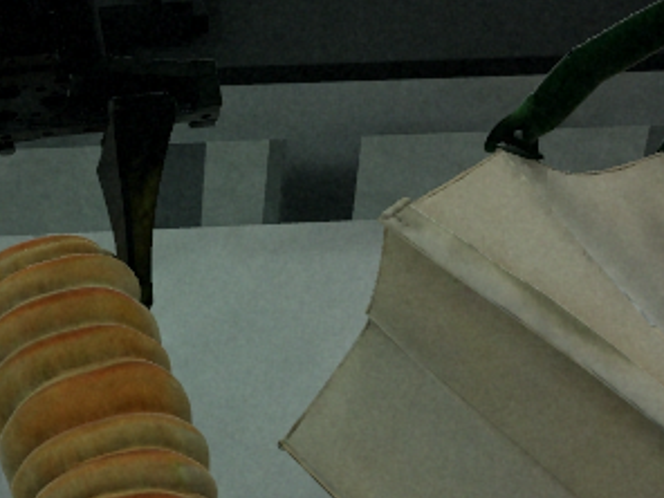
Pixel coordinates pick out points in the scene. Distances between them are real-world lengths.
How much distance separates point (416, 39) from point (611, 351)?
39.9 cm

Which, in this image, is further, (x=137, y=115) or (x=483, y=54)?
(x=483, y=54)

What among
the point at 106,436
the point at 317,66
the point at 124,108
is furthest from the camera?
the point at 317,66

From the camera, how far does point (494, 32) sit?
1.070m

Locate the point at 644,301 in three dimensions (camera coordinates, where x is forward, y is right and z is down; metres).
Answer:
(0.749, 0.109, 0.018)

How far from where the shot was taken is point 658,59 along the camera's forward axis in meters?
1.070

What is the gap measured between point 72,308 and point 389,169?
1.763 m

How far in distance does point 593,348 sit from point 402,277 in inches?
3.26

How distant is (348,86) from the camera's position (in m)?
1.056

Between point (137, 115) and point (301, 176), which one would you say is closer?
point (137, 115)

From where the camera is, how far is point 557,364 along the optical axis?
0.705m

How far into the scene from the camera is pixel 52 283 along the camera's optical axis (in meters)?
0.717

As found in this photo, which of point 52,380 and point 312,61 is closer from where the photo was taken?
point 52,380

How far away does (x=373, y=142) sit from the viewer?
250.4 centimetres

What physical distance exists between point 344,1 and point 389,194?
133.8 cm

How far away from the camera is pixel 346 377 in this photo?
2.510 ft

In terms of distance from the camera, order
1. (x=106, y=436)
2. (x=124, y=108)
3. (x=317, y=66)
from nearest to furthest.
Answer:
(x=106, y=436) < (x=124, y=108) < (x=317, y=66)

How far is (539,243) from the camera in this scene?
2.384 feet

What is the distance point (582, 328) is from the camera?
27.21 inches

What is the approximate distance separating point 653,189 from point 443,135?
1.675 meters

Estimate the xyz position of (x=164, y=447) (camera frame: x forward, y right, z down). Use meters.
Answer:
(0.677, -0.053, 0.064)

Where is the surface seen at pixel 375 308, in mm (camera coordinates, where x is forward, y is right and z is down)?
(760, 16, 21)
